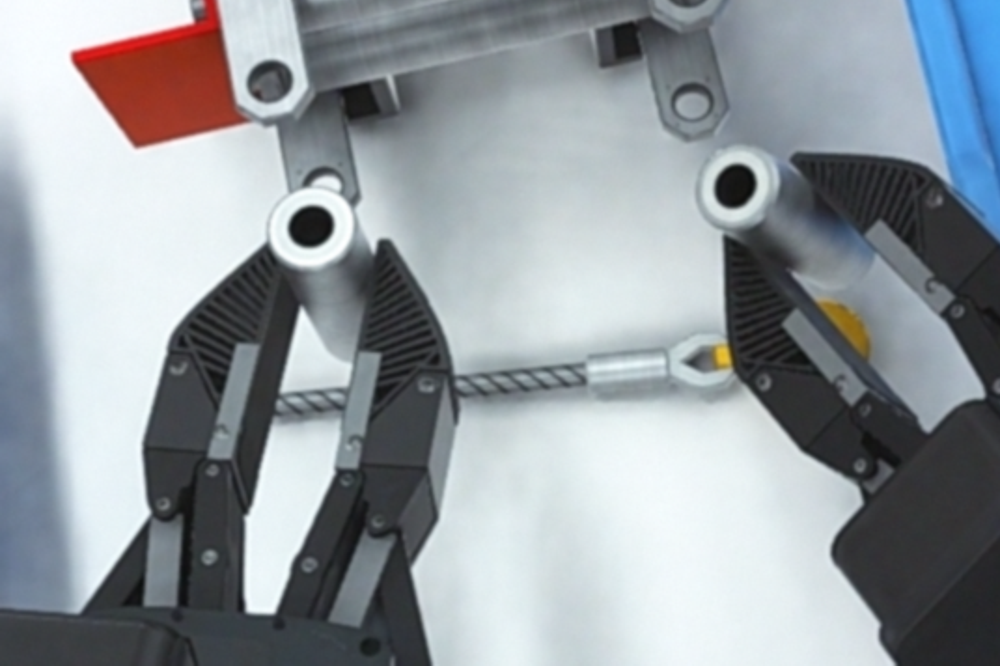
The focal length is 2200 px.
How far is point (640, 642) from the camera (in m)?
0.716
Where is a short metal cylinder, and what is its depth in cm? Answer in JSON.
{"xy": [767, 219], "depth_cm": 57.0}
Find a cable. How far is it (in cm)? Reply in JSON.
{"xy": [625, 377], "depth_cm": 73.1}
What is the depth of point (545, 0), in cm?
63.3
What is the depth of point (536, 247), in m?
0.760
